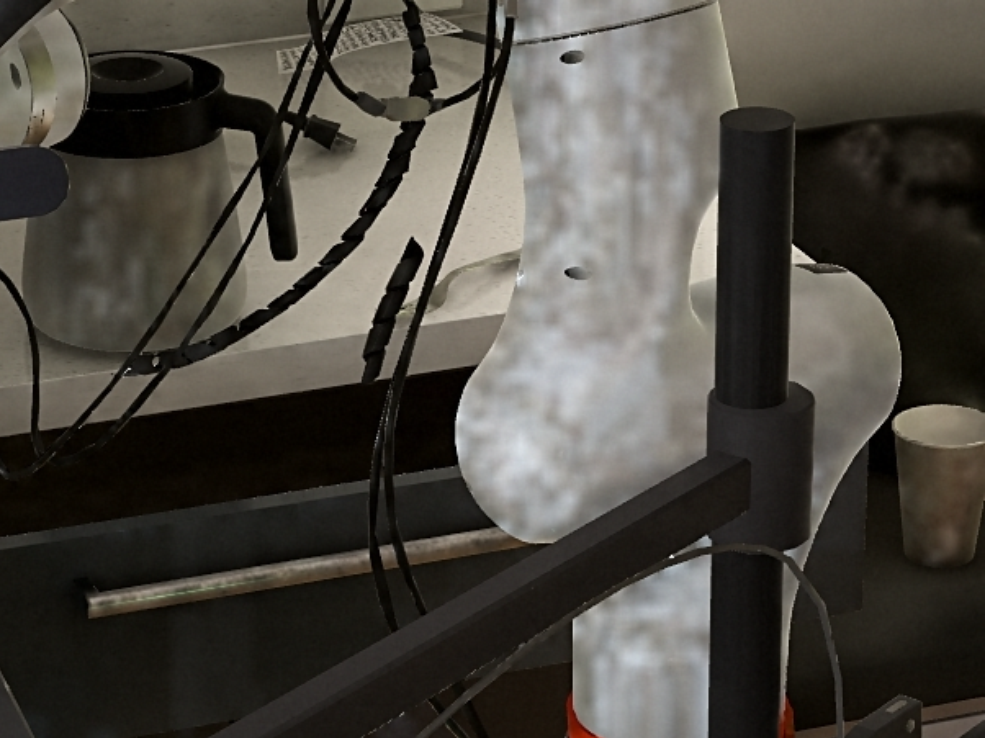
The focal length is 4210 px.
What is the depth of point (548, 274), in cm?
206.7
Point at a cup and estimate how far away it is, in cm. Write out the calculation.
Pixel: (951, 434)
Endpoints: (938, 404), (938, 567)
Size in the image = 567 − 404 = 163 px
Actual size ≈ 13.5 cm
Distance = focal length × actual size / size in the image = 4210 × 13.5 / 163 = 348.7 cm
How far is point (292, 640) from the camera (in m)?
2.786
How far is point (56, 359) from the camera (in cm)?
286.8
